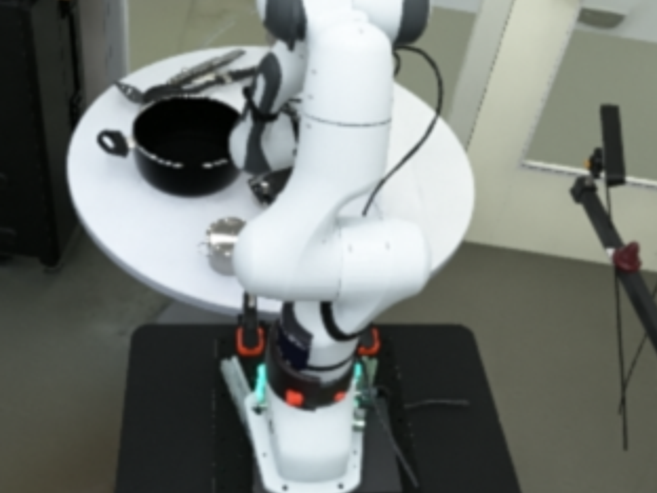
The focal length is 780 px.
Query: Give me the depth of the black pot seen at 190,129.
Result: 5.7 ft
Query: Give me the depth of point 340,441.
Result: 3.7 ft
Query: Give me the depth of point 53,420.
Result: 6.8 ft
Query: Give me the depth of point 17,258.
Result: 8.0 ft
